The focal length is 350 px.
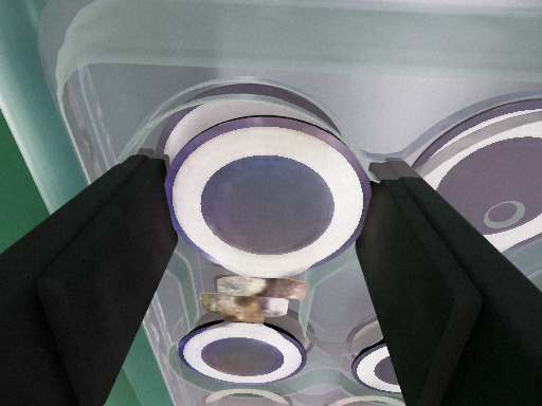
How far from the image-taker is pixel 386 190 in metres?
0.061

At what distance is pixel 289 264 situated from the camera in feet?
0.281

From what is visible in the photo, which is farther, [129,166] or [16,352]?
[129,166]

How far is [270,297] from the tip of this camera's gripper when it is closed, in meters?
0.033

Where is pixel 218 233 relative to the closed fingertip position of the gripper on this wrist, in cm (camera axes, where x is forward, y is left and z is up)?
(0.1, 1.1, -0.7)

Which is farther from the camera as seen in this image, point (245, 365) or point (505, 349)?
point (245, 365)

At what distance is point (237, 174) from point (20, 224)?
108 mm

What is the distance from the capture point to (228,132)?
0.062 m

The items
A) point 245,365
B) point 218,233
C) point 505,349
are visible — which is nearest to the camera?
point 505,349

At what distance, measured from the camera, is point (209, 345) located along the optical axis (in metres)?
0.114

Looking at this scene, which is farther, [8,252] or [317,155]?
[317,155]

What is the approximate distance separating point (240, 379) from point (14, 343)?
10.9cm

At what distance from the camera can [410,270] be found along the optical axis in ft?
0.163

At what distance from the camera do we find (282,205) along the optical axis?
0.073 m

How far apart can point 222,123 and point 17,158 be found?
8.7 cm

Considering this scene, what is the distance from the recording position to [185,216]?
0.076 m

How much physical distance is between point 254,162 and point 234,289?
0.142 ft

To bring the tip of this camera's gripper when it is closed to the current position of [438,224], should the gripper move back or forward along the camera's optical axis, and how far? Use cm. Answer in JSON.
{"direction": "back", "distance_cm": 2.9}

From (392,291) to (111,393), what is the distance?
245mm

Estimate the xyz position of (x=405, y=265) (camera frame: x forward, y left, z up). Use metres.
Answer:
(0.051, -0.020, -0.009)

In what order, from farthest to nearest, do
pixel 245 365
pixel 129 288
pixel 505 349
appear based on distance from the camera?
pixel 245 365
pixel 129 288
pixel 505 349

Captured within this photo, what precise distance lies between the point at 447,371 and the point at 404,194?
28 millimetres

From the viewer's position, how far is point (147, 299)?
0.209ft

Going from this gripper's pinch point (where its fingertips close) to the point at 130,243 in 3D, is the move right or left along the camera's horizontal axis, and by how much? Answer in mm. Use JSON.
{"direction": "left", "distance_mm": 21}

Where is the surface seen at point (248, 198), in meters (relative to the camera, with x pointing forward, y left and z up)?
(0.072, 0.005, 0.001)

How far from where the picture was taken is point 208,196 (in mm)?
72

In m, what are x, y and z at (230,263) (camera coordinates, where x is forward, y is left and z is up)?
(0.086, 0.010, -0.015)
